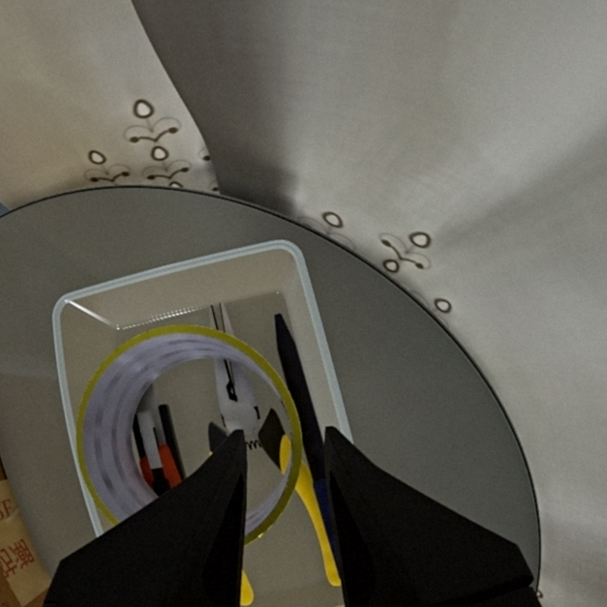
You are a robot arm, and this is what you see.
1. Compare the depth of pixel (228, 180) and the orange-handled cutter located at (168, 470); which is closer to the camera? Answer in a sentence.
Between pixel (228, 180) and the orange-handled cutter located at (168, 470), the one closer to the camera is the orange-handled cutter located at (168, 470).
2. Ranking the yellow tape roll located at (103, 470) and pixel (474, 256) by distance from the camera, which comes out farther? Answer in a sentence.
From the camera's viewpoint, the farther of the yellow tape roll located at (103, 470) and pixel (474, 256) is pixel (474, 256).
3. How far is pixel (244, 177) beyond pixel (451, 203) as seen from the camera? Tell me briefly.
Along the optical axis, pixel (244, 177) lies beyond pixel (451, 203) by 6.5cm.
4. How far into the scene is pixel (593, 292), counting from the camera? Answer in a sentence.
As far as I can tell, pixel (593, 292) is 8.8cm from the camera.
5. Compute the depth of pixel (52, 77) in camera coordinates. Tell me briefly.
The estimated depth of pixel (52, 77) from the camera is 11.7cm.
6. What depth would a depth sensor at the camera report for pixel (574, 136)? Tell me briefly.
The depth at pixel (574, 136) is 6.6cm.
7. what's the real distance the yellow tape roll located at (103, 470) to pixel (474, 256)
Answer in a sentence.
As the crow flies, the yellow tape roll located at (103, 470) to pixel (474, 256) is 17.7cm.
